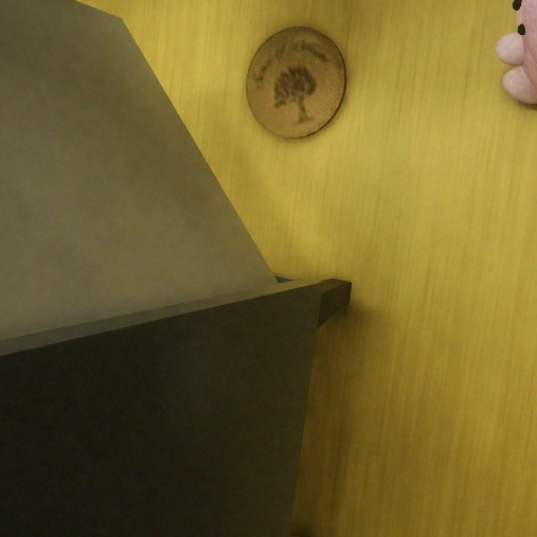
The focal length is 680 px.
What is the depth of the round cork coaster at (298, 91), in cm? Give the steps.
Real span ≈ 10.2 cm
Edge pixels: (296, 26), (296, 138)
Span in pixels = 138 - 26 = 112 px
Depth = focal length × real span / span in pixels = 680 × 10.2 / 112 = 61.9 cm
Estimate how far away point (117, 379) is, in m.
0.31
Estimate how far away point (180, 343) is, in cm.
34.9
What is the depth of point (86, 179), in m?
0.39
